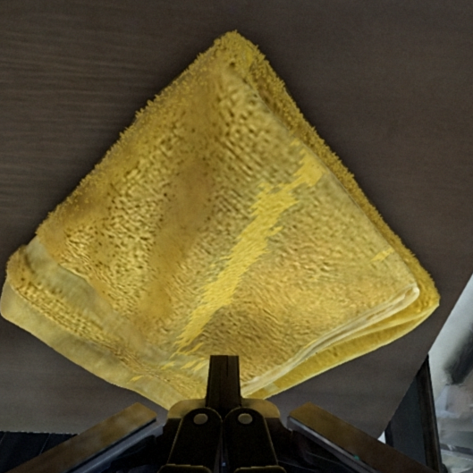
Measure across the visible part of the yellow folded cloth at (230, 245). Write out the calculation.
Physical size: about 17.5 cm
Opposite edges: (76, 363), (342, 162)
Apparent size = sqrt((342 - 76)^2 + (363 - 162)^2) = 333 px
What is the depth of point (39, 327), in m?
0.189
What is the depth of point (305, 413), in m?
0.099
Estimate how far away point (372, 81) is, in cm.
14.4
